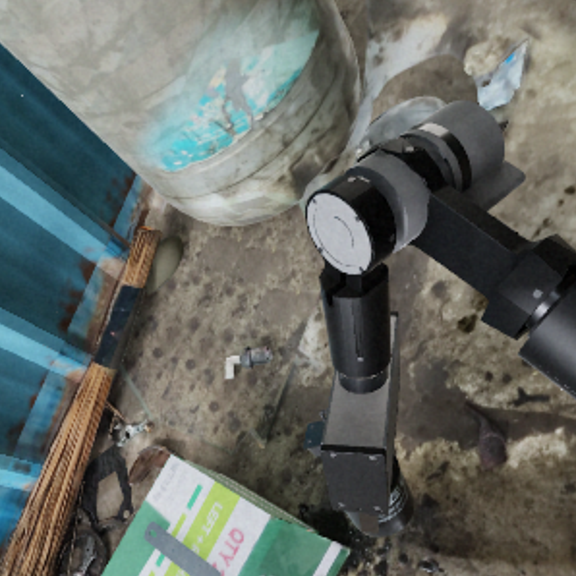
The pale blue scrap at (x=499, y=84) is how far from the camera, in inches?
33.5 inches
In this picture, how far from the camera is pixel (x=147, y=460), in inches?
31.7 inches
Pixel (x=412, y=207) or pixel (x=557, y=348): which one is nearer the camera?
Pixel (x=557, y=348)
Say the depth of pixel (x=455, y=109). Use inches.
14.5 inches
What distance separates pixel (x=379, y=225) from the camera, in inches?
12.5 inches
